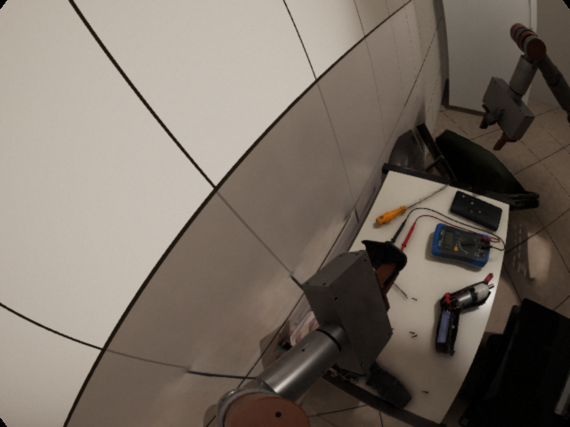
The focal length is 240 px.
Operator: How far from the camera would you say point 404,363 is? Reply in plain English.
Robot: The distance between the lens and point 404,363 is 15.0in.
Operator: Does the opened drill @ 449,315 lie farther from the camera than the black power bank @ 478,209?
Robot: No.
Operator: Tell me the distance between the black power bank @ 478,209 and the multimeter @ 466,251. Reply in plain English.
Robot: The 3D distance between the black power bank @ 478,209 and the multimeter @ 466,251 comes to 5.4in.
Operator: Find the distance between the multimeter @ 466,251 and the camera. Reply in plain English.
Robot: The multimeter @ 466,251 appears at a camera distance of 16.8in.
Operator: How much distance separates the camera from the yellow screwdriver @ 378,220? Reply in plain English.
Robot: Relative to the camera, the yellow screwdriver @ 378,220 sits at a depth of 22.6in.
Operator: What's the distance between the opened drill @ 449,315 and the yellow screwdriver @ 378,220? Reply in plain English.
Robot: A string stretched from the opened drill @ 449,315 to the yellow screwdriver @ 378,220 would measure 11.3in.
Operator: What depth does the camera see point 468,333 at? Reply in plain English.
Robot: The photo places point 468,333 at a depth of 13.9in.
